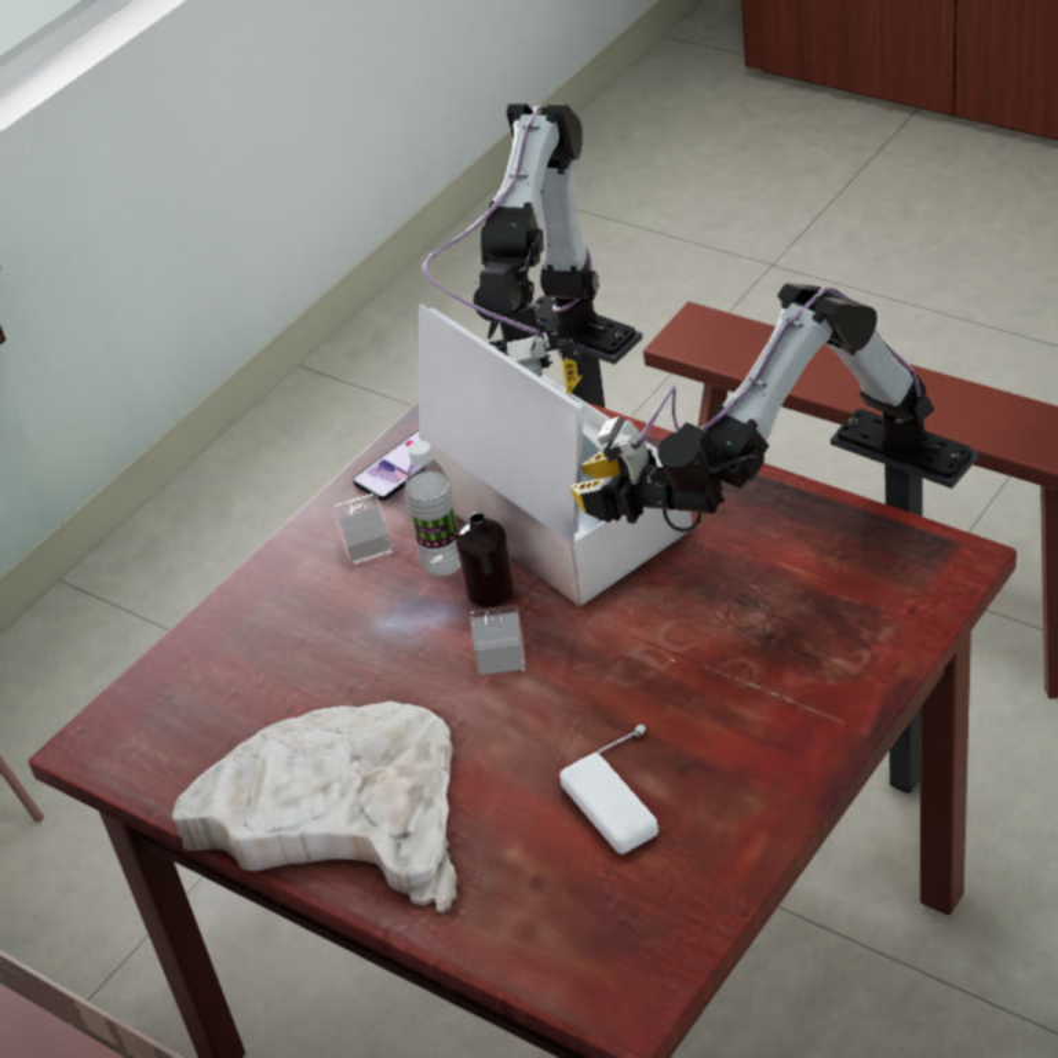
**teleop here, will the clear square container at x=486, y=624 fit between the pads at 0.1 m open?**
Yes

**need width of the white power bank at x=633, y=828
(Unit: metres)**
0.07

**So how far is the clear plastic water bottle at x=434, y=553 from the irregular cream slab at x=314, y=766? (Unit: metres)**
0.41

